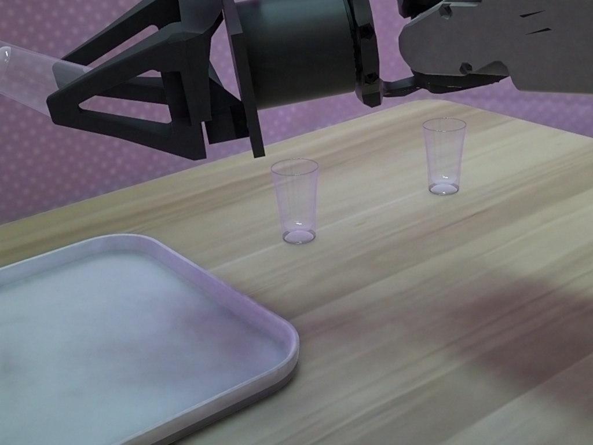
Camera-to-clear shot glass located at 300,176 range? roughly 59.1 centimeters
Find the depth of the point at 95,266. roughly 59.9 centimeters
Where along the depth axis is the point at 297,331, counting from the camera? roughly 51.0 centimeters
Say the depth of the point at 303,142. roughly 81.8 centimeters
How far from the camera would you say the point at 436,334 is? roughly 49.8 centimeters
